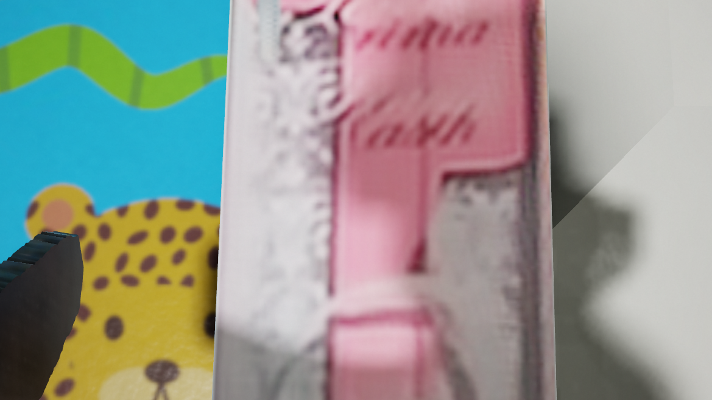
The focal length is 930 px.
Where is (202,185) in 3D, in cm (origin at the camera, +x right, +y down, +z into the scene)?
(-4.4, -0.4, 26.8)

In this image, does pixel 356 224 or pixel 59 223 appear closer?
pixel 356 224

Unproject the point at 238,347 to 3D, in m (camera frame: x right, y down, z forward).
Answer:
(-0.017, 0.021, 0.132)

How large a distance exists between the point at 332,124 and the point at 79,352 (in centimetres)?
15.2

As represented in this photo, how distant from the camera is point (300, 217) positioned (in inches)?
5.33

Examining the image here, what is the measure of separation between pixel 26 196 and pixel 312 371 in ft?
0.54

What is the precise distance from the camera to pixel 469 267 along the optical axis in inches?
5.28

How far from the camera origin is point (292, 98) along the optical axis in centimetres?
13.9

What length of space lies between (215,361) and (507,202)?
48 mm

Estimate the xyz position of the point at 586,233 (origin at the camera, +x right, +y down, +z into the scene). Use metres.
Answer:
(0.122, 0.018, 0.491)

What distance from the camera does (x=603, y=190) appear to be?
1.626ft

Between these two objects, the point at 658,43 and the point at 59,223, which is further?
the point at 658,43

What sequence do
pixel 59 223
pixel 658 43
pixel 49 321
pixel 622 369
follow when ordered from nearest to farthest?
pixel 49 321, pixel 59 223, pixel 622 369, pixel 658 43

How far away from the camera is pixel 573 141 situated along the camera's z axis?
1.643 feet

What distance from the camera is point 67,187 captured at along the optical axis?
0.27m

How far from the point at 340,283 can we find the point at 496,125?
33mm

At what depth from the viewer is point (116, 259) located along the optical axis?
26.4 cm

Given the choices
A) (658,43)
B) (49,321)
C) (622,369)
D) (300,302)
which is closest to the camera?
(49,321)

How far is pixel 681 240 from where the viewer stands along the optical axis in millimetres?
490

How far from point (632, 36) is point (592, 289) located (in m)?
0.14

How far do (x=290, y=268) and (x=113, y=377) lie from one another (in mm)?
142

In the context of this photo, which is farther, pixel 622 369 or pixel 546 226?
pixel 622 369

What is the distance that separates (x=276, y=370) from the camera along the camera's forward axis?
0.13 metres
